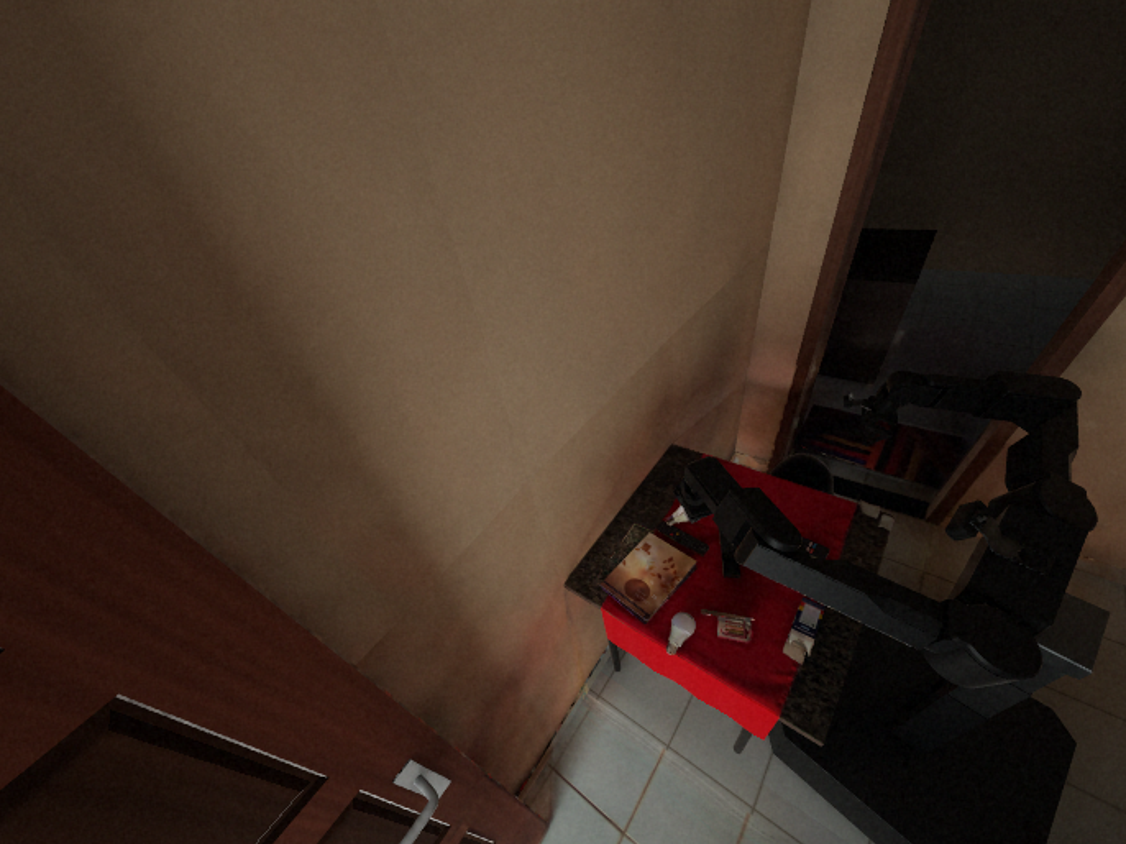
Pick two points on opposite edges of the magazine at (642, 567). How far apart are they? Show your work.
True span: about 16.3 cm
Edge pixels: (627, 555), (671, 592)
Span in pixels = sqrt((671 - 627)^2 + (592 - 555)^2) = 57 px
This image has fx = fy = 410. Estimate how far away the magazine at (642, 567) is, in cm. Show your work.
Depth = focal length * true span / span in pixels = 410 * 16.3 / 57 = 117.2 cm
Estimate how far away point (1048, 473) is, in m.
0.880
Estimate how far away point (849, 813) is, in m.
1.254
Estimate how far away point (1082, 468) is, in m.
1.497
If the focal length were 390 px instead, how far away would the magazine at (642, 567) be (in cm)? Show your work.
Depth = focal length * true span / span in pixels = 390 * 16.3 / 57 = 111.5 cm
